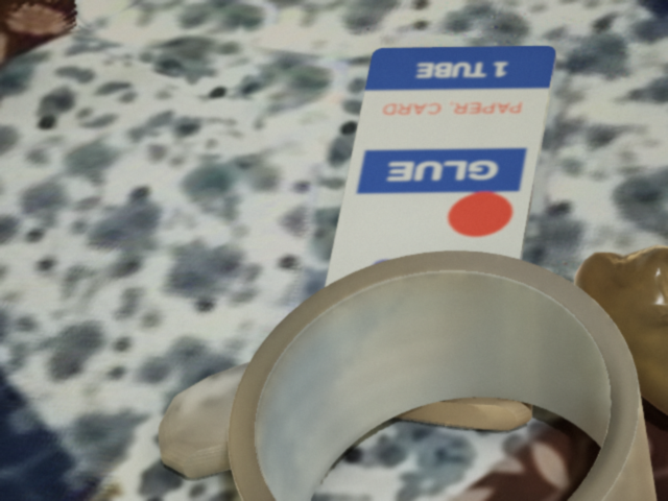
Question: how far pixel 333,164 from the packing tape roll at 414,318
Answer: The distance is about 4.0 inches.

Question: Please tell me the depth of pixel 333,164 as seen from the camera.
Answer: That's 24.3 inches.

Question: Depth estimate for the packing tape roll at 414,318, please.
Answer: It's roughly 20.6 inches from the lens.

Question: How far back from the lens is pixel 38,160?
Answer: Depth: 24.8 inches.

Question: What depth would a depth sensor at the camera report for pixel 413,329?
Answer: Estimated at 20.7 inches.

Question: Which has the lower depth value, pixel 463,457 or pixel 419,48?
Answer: It looks like pixel 463,457 is nearer.

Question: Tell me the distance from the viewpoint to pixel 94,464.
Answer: 22.1 inches, roughly.

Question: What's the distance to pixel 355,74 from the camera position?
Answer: Roughly 25.1 inches from the viewpoint.

